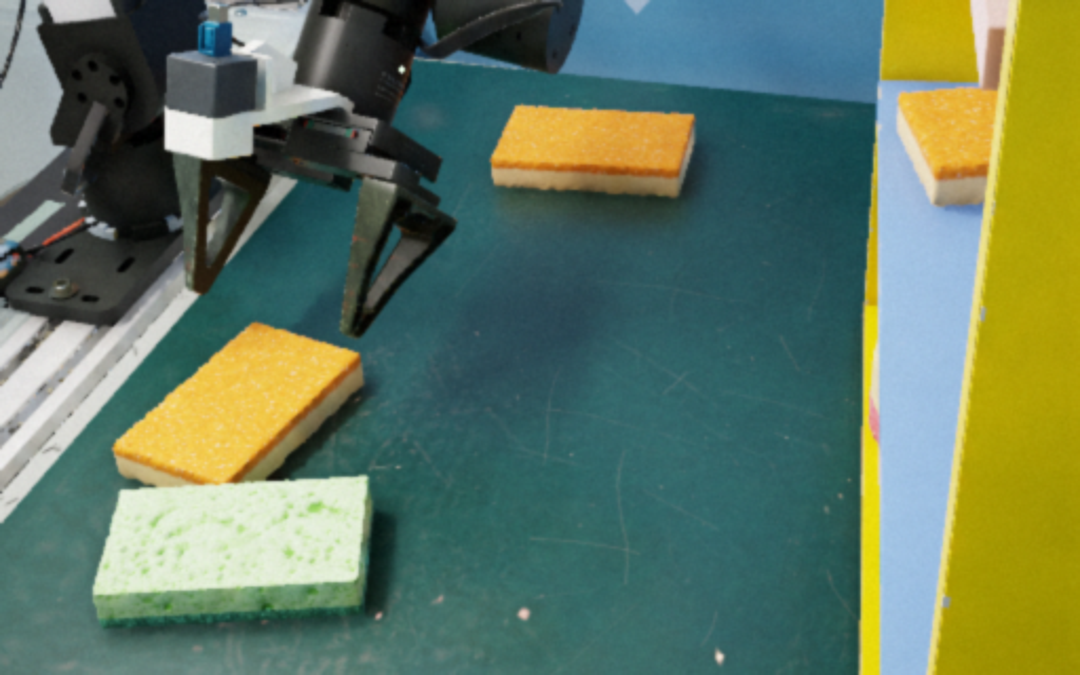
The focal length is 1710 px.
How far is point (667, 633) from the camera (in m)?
0.724
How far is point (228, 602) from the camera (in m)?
0.738
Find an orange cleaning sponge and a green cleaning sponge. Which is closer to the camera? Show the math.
Orange cleaning sponge: at (264, 368), depth ~ 86.3 cm
Green cleaning sponge: at (317, 538), depth ~ 75.5 cm
Compare the depths: 75.5 < 86.3
Closer: green cleaning sponge
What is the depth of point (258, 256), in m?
0.986
